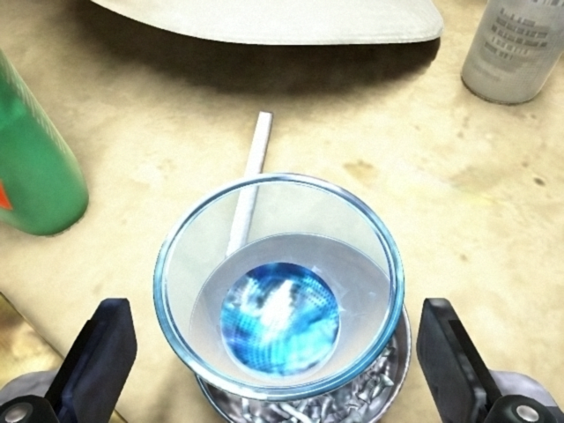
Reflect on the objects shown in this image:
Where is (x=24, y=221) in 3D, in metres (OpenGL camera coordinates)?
(-0.130, -0.005, -0.225)

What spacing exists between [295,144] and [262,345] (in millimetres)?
134

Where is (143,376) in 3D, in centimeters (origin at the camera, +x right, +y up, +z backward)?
(-6.1, -7.2, -19.5)

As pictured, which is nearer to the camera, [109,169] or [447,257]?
[447,257]

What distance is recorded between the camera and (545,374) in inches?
7.60

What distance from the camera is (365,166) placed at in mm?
261

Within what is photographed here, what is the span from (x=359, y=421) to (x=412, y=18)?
0.24 metres

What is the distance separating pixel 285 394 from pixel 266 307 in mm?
66

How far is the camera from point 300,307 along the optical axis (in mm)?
187

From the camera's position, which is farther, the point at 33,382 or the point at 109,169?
the point at 109,169

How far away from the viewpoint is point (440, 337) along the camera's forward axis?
4.57 inches

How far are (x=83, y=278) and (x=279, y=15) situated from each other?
17.3cm

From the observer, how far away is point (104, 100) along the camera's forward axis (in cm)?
29.6

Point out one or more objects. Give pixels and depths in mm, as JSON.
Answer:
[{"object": "clear cup", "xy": [339, 310], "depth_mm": 178}, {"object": "thin stick", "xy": [260, 144], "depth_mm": 262}]

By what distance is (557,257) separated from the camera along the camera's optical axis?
22.5 centimetres

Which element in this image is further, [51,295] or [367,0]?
[367,0]

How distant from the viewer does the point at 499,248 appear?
0.23 m

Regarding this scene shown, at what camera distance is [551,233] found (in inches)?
9.17
